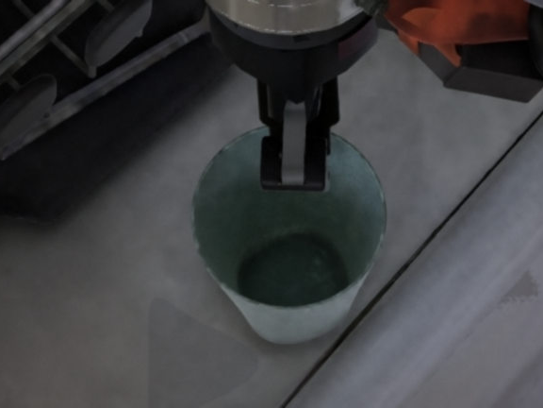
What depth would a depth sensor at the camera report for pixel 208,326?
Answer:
4.1 feet
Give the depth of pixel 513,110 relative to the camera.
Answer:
4.2 feet
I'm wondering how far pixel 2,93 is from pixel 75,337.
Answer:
0.4 feet
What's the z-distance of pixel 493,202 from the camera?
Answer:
4.1 feet
